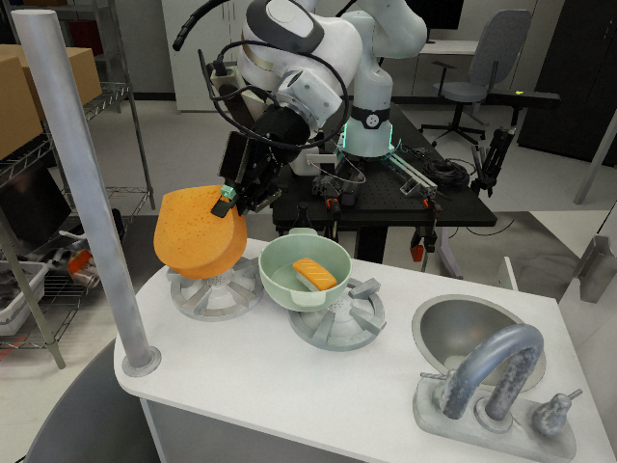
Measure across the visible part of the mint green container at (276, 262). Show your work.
Actual size ≈ 12.0 cm
Opposite edges: (264, 247), (342, 293)
Size in pixels = sqrt((342 - 264)^2 + (293 - 247)^2) = 91 px
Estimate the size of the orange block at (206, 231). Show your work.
Actual size ≈ 11.8 cm
Opposite edges: (154, 238), (246, 227)
Size in pixels = sqrt((246 - 154)^2 + (238 - 227)^2) = 93 px
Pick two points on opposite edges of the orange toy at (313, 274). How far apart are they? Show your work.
Actual size ≈ 3.3 cm
Opposite edges: (304, 285), (321, 266)
Size in pixels = sqrt((321 - 304)^2 + (285 - 266)^2) = 25 px
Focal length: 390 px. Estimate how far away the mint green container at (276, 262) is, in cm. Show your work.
Depth = focal length * actual size / size in pixels = 390 * 12.0 / 91 = 51.4 cm
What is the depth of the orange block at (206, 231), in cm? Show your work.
Depth = focal length * actual size / size in pixels = 390 * 11.8 / 93 = 49.5 cm
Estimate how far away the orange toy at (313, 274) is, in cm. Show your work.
Depth = focal length * actual size / size in pixels = 390 * 3.3 / 25 = 51.5 cm
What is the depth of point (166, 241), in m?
0.496
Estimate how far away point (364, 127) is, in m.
1.159
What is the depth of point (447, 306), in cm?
56.8
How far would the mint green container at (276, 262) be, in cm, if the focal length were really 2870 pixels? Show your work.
Depth = focal length * actual size / size in pixels = 2870 * 12.0 / 91 = 378.5 cm
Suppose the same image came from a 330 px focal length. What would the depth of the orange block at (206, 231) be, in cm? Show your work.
Depth = focal length * actual size / size in pixels = 330 * 11.8 / 93 = 41.9 cm
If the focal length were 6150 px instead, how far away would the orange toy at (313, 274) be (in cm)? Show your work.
Depth = focal length * actual size / size in pixels = 6150 * 3.3 / 25 = 811.8 cm
